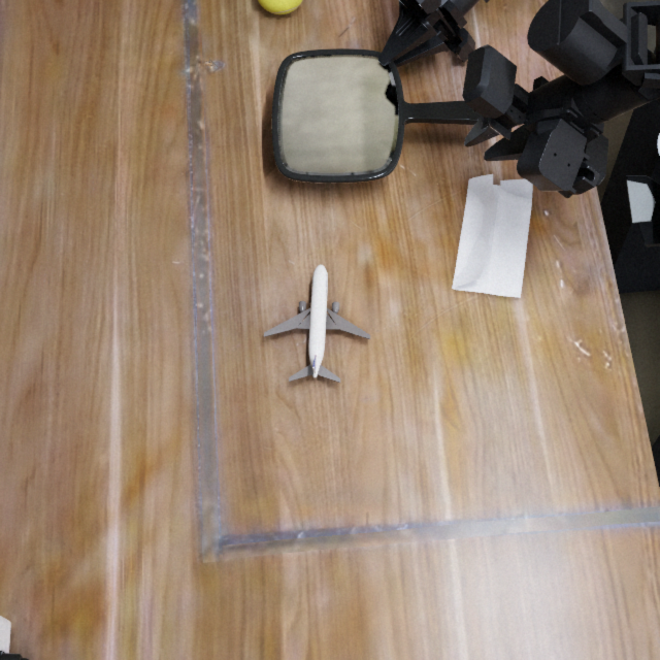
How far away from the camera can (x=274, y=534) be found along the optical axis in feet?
3.647

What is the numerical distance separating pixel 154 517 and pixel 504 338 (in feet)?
1.387

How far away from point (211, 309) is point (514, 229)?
0.355 m

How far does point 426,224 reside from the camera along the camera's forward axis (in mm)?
1267

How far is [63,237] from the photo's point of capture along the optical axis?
4.183 ft

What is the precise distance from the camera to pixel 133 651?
3.495ft

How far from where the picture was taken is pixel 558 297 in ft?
4.000

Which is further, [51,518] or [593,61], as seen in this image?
[51,518]

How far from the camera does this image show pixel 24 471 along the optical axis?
115.0cm

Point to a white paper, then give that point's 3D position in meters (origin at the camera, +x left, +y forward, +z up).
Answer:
[486,205], at (-0.181, 1.261, 0.144)

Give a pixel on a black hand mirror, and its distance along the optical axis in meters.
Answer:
(344, 142), 1.249 meters

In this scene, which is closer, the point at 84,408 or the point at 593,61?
the point at 593,61

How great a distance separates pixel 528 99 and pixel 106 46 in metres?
0.608

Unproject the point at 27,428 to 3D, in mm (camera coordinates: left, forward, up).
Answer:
(325, 1172, -106)

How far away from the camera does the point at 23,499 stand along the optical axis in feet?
3.730

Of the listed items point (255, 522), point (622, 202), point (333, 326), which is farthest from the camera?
point (622, 202)

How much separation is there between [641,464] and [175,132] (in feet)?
2.201

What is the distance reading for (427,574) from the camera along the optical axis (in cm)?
108.8

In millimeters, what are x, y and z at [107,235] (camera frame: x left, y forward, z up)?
(260, 1274, 110)
